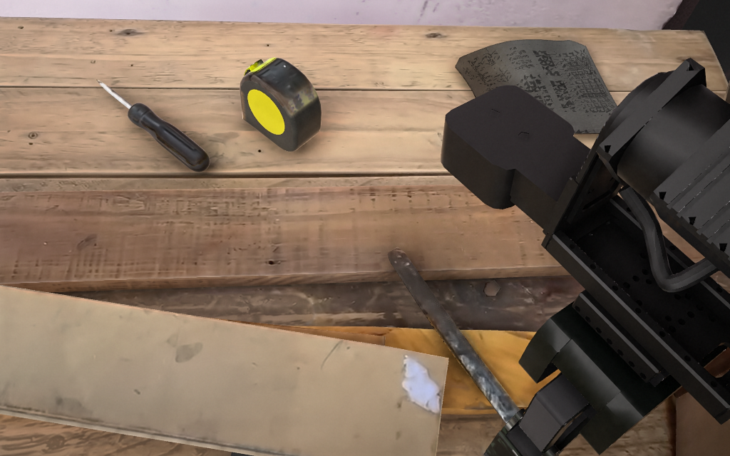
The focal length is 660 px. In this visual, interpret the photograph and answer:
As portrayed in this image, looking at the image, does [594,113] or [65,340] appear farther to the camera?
[594,113]

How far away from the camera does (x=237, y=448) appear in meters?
0.381

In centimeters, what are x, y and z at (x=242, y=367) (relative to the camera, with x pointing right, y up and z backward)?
(-7.6, -8.6, -40.8)

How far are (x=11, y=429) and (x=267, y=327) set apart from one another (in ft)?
0.588

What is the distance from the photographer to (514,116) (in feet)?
1.013

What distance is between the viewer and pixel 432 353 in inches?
18.51

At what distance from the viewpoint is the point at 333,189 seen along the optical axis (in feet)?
1.764

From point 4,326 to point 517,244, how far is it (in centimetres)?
36.8

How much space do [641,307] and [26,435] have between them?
38.0 centimetres

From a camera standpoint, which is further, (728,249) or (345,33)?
(345,33)

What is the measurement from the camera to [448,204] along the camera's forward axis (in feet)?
1.773

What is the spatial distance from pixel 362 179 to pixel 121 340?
24.5 cm

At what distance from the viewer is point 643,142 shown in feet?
0.725

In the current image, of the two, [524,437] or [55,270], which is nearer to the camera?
[524,437]

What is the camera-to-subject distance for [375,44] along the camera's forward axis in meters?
0.660

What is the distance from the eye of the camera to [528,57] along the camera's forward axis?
2.129 ft

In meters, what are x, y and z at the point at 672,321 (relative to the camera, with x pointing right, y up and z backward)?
(0.126, -0.039, -0.271)
